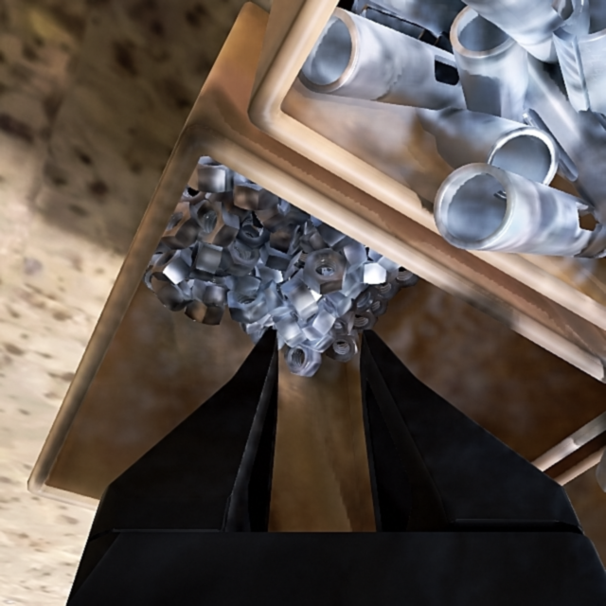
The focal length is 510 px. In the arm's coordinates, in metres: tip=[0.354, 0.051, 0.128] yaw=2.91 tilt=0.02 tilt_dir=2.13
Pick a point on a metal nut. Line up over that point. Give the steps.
Metal nut: at (227, 224)
Going straight down, the gripper lands at: (314, 263)
Offset right in the picture: about -0.029 m
Offset up in the picture: about 0.018 m
Picture right, in the arm's axes = (cos(yaw), sin(yaw)) = (cos(2.91), sin(2.91)) = (-0.973, 0.230)
Picture up, in the arm's axes = (-sin(yaw), cos(yaw)) = (-0.230, -0.973)
Move = offset right * picture right + offset up * picture up = -0.029 * (-0.973, 0.230) + 0.018 * (-0.230, -0.973) = (0.024, -0.024) m
Goal = tip + move = (0.354, 0.051) + (0.024, -0.024) = (0.378, 0.027) m
Length of the move = sqrt(0.024^2 + (-0.024)^2) = 0.034 m
Already lined up (within 0.02 m)? 0.034 >= 0.02, so no
